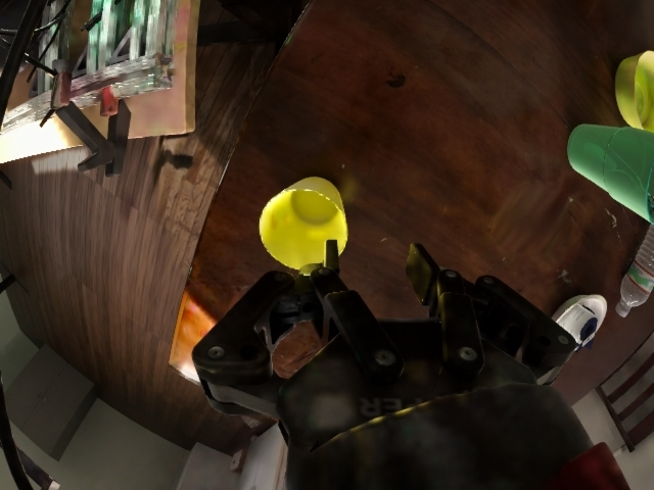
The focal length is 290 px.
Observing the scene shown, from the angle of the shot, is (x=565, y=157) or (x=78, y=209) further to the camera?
(x=78, y=209)

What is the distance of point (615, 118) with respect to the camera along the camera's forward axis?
0.693 ft

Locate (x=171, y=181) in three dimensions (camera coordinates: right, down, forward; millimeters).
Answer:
(-691, -283, 1120)

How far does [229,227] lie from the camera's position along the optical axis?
1.129 feet

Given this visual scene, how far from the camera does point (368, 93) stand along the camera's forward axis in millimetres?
257

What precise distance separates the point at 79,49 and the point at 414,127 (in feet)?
1.496

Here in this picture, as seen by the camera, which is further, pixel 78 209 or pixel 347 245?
pixel 78 209

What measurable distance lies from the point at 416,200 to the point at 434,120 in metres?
0.090

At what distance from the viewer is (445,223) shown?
1.028 feet

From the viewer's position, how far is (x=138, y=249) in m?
1.317

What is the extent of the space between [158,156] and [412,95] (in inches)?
46.71

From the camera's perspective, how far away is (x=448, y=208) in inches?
12.00

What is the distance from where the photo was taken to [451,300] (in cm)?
9.8

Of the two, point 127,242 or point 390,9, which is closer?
point 390,9

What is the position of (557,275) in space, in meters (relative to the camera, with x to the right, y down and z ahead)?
(0.342, 0.045, 0.327)

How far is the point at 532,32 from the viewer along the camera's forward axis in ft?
0.634

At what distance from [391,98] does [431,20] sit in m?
0.098
